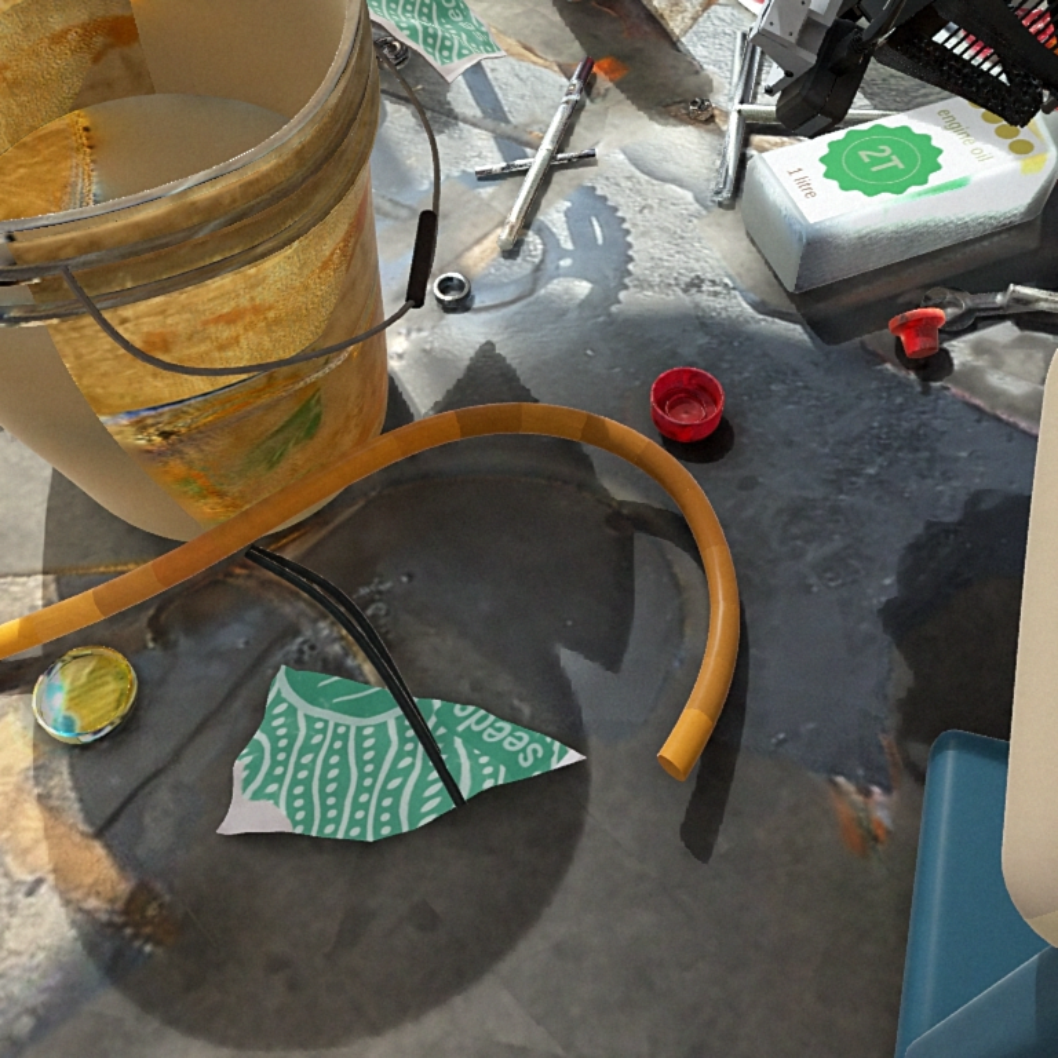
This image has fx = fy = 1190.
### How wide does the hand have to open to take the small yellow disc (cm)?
5.2

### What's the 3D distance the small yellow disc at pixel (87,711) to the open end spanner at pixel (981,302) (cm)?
57.4

